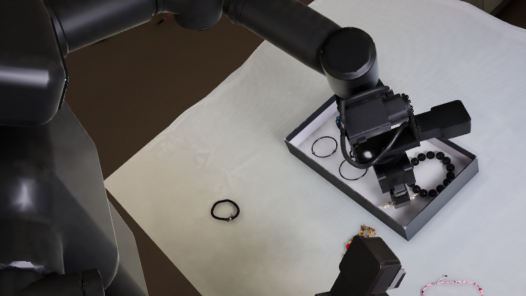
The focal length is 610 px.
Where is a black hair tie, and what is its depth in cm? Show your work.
Location: (229, 201)
Edge pixels: (222, 220), (228, 199)
Span in pixels = √((228 − 222)² + (220 − 199)²) = 22 px
Physical span ≈ 4.2 cm
Depth = focal length × physical span / span in pixels = 610 × 4.2 / 22 = 116.5 cm
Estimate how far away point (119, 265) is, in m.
0.744
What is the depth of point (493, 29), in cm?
122.6
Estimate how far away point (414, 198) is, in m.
1.020
